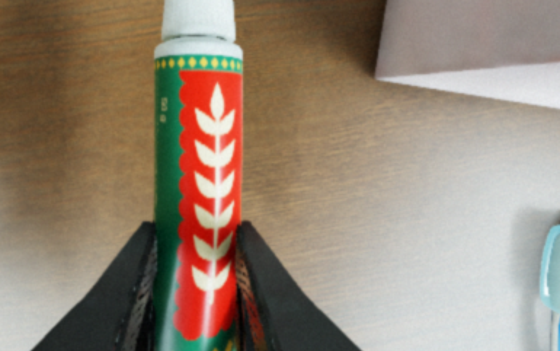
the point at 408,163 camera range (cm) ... 17.6
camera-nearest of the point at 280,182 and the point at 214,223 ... point at 214,223
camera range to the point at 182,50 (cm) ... 7.0
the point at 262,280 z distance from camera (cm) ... 6.6
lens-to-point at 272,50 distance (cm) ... 15.0
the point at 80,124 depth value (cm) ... 13.4
